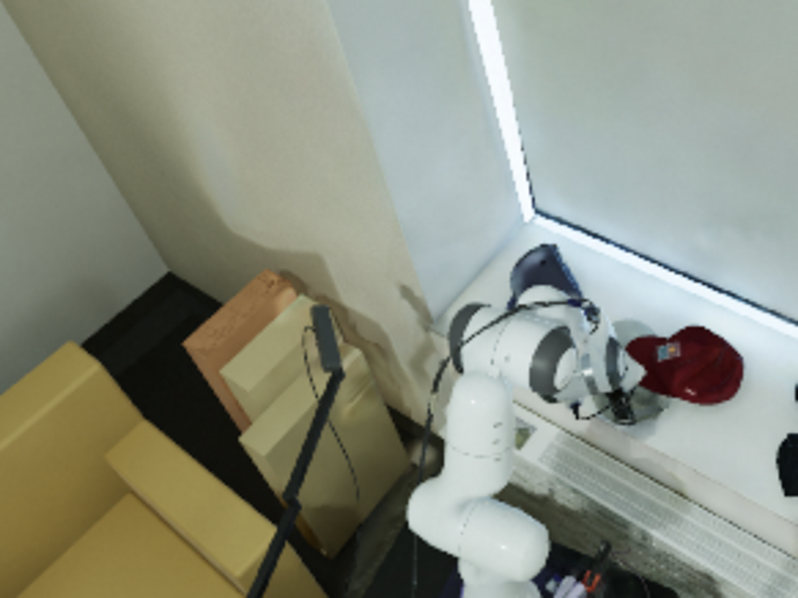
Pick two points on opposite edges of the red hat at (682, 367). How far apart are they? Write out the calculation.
Actual span ≈ 18.3 cm
Opposite edges: (675, 397), (694, 323)
Span in the image = √((694 − 675)² + (397 − 323)²) = 76 px
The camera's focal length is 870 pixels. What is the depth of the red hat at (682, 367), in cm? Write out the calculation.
Distance = focal length × actual span ÷ span in the image = 870 × 18.3 ÷ 76 = 209.5 cm
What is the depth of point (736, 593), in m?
1.879
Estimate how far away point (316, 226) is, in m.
2.346
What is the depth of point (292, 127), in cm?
205.2
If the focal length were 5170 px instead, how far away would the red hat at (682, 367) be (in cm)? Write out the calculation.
Distance = focal length × actual span ÷ span in the image = 5170 × 18.3 ÷ 76 = 1244.9 cm
